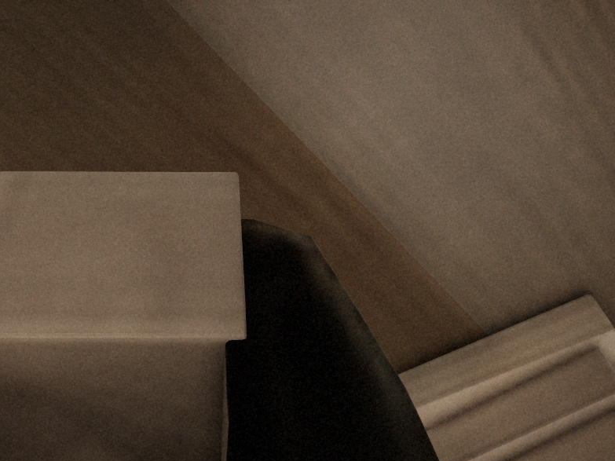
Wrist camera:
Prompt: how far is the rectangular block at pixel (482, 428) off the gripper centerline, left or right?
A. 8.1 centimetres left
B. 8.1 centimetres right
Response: B

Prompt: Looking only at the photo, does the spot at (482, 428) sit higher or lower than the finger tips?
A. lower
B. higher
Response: A

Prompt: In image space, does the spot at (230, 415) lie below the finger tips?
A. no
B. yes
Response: B

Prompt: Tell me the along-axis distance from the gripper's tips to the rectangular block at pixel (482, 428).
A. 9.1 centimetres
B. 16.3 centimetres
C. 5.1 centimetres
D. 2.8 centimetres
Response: C

